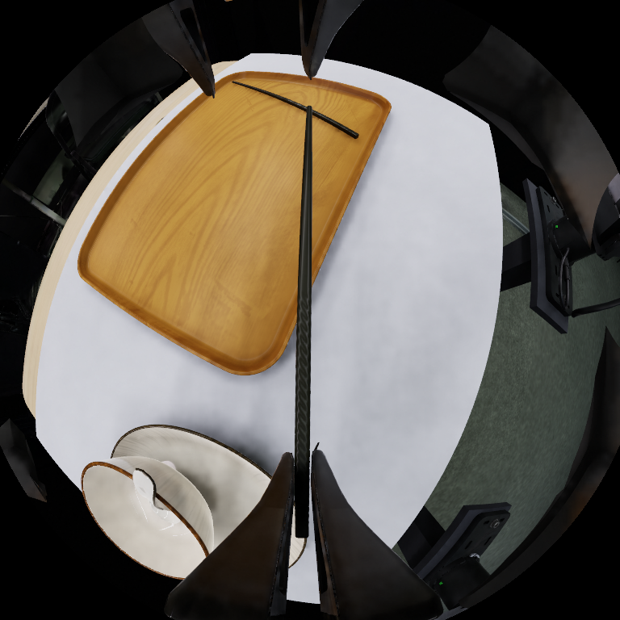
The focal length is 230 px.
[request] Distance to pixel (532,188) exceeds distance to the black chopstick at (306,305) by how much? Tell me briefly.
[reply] by 0.120 meters
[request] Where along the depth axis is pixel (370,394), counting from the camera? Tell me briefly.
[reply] Roughly 0.168 meters from the viewpoint.
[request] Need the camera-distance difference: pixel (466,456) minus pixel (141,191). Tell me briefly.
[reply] Around 0.538 meters deeper.
